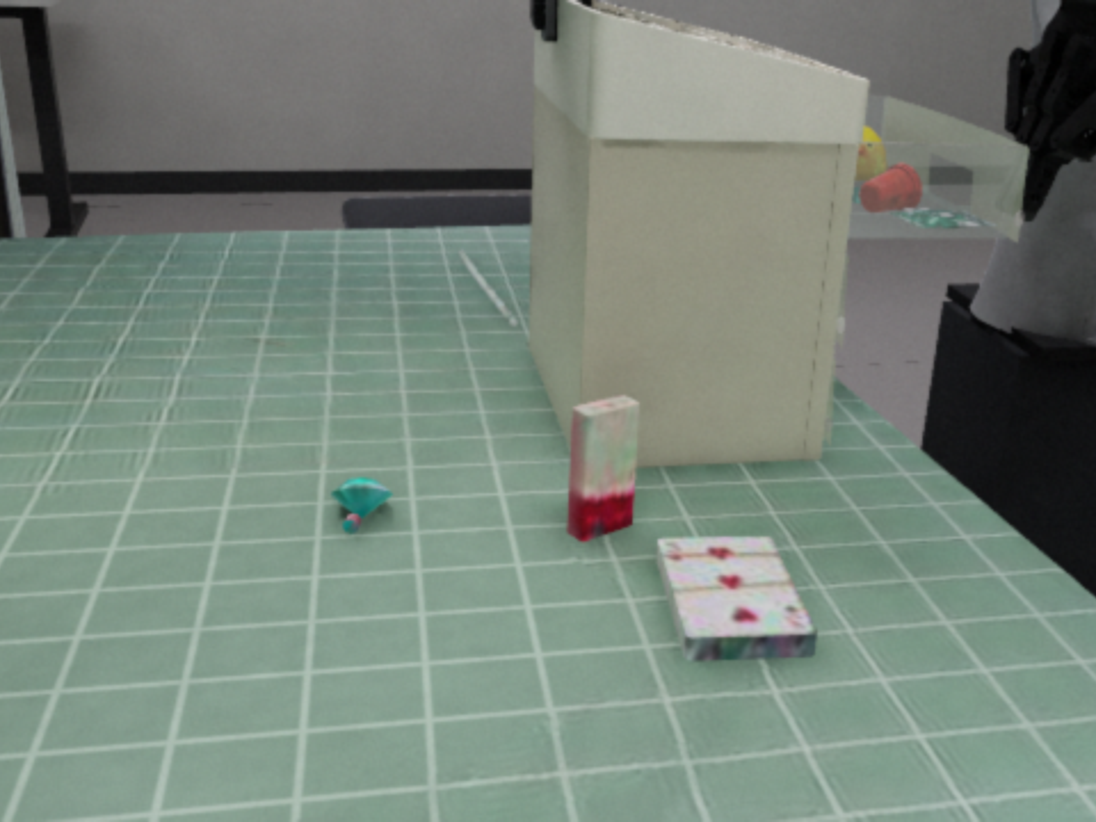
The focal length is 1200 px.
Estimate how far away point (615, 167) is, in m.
0.624
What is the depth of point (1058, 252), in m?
0.930
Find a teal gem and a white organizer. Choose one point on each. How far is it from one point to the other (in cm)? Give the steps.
Teal gem: pixel (371, 496), depth ~ 61.3 cm
White organizer: pixel (724, 320), depth ~ 67.2 cm
Difference in the image plane ~ 20.7 cm
Depth difference = 67.2 - 61.3 = 5.9 cm
Straight-line distance = sqrt(difference in the image plane**2 + depth difference**2) = sqrt(20.7**2 + 5.9**2) = 21.5 cm
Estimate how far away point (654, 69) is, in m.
0.607
